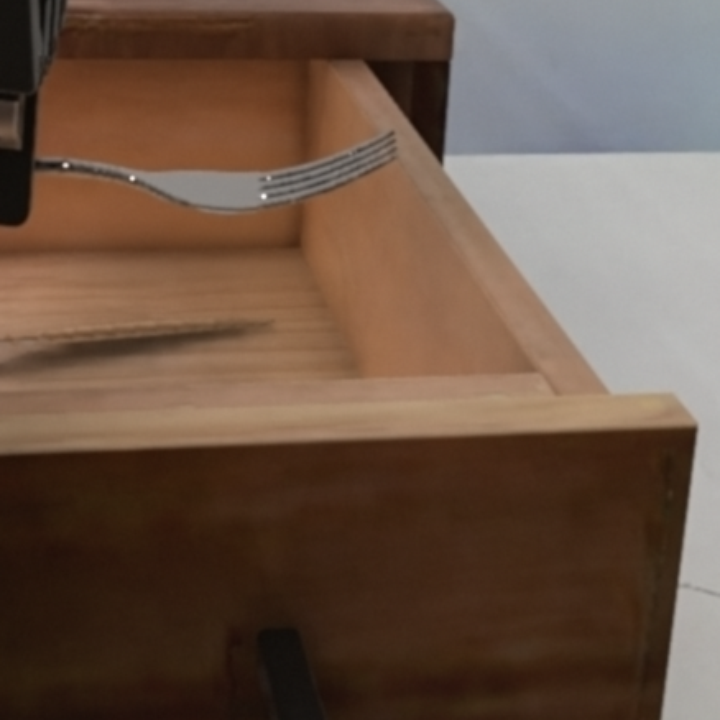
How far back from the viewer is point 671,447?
413 mm

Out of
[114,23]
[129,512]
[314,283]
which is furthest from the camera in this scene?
[314,283]

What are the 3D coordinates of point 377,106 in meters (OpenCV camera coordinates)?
(0.006, -0.085, 0.628)

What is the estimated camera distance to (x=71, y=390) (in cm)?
41.1

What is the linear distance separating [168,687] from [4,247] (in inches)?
13.44

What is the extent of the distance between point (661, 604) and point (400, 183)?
0.611ft

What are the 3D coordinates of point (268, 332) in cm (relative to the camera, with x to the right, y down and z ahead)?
(-3.2, -1.0, 66.5)

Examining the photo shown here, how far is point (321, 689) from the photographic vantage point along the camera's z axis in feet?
1.379

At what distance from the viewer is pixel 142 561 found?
1.308 ft

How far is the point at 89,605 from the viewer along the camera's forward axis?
40.1cm

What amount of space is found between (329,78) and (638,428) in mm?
301

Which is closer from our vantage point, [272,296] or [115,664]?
[115,664]

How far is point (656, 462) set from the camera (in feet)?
1.358

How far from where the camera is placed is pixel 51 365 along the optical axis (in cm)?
62.9

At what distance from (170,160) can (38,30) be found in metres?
0.284

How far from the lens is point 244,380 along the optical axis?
62.7cm

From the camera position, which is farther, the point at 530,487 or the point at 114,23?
the point at 114,23
